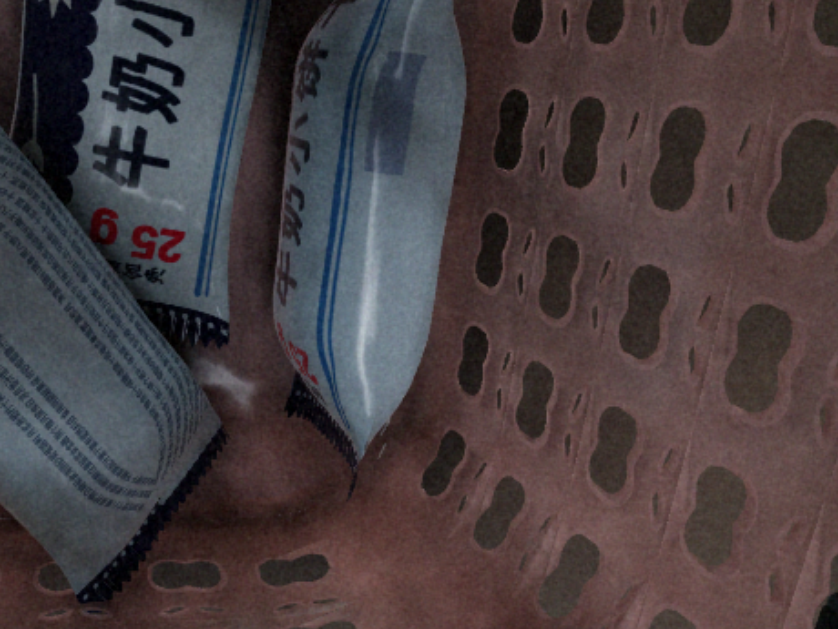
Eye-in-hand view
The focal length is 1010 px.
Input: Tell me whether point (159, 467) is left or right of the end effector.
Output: left
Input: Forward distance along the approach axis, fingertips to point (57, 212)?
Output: 96 millimetres
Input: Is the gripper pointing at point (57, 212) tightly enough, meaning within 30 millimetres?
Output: no
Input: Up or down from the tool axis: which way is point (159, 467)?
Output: down
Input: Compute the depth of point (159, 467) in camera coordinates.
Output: 184 millimetres
